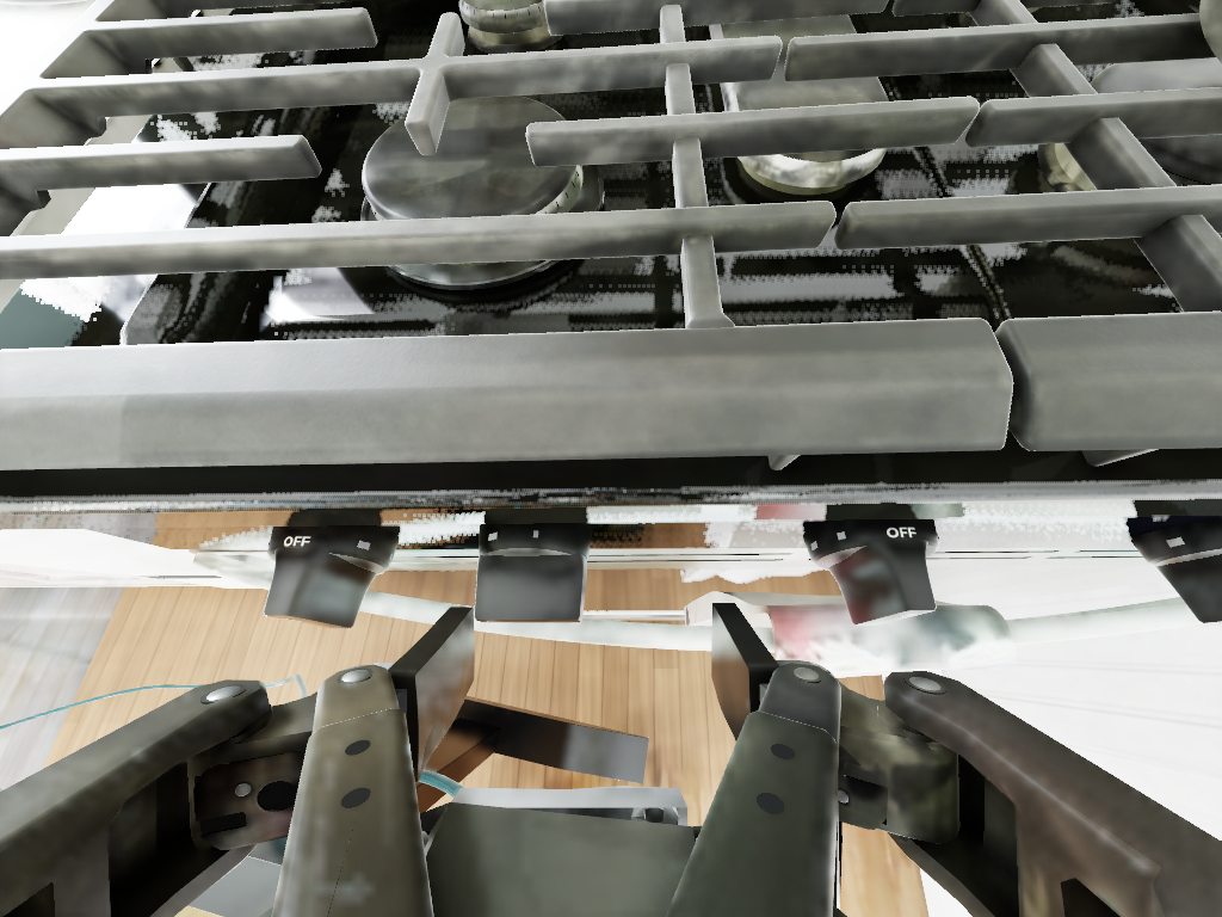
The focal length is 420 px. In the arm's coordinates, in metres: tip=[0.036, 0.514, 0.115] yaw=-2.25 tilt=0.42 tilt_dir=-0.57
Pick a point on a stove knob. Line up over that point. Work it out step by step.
Stove knob: at (322, 567)
Where the gripper would land: (610, 638)
Error right in the picture ≈ -0.122 m
Error up in the picture ≈ 0.026 m
Picture right, in the arm's axes = (cos(yaw), sin(yaw)) = (cos(-2.25), sin(-2.25)) = (-0.628, -0.778)
Picture up, in the arm's axes = (-sin(yaw), cos(yaw)) = (0.778, -0.628)
Move = error right × picture right + error up × picture up = -0.122 × (-0.628, -0.778) + 0.026 × (0.778, -0.628) = (0.097, 0.079) m
New position = tip + move = (0.036, 0.514) + (0.097, 0.079) = (0.133, 0.593) m
Length of the move = √(0.097² + 0.079²) = 0.125 m
Lined up before the move (within 0.02 m)? 0.125 ≥ 0.02, so no
